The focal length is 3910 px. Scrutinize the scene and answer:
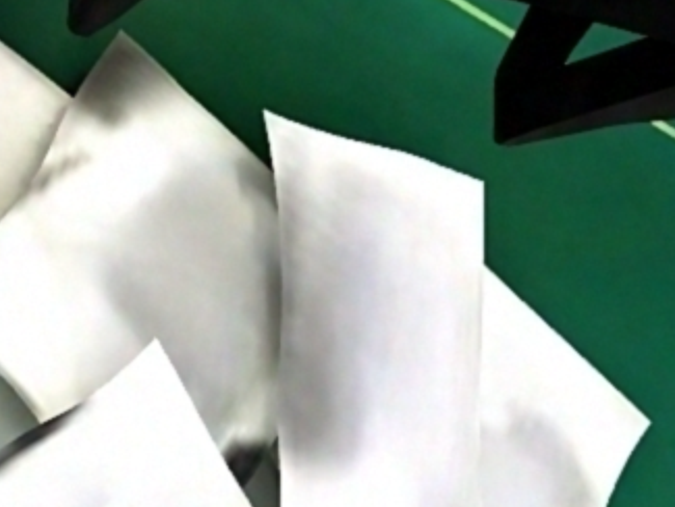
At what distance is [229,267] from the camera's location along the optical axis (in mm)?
664

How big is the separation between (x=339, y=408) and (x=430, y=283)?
39 mm

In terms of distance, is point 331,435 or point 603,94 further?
point 331,435

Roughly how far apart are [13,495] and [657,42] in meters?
0.12

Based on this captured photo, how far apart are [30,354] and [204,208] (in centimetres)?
5.0

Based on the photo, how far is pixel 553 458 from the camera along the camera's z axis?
2.326 ft

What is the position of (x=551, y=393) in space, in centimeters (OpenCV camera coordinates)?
(3.9, 2.6, 71.5)

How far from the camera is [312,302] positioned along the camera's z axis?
0.67 metres

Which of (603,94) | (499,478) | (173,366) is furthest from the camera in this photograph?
(499,478)

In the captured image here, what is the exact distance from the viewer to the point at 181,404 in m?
0.63

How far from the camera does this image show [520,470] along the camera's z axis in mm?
701

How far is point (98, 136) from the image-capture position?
671mm

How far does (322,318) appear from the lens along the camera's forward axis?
66.4 centimetres

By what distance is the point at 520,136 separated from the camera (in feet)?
2.07

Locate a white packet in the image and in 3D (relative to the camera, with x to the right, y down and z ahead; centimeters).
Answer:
(416, 329), at (1.4, 1.3, 67.9)

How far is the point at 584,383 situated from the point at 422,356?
0.06 m

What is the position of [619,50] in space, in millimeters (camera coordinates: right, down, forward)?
(44, -31, 604)

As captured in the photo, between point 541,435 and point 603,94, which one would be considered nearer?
point 603,94
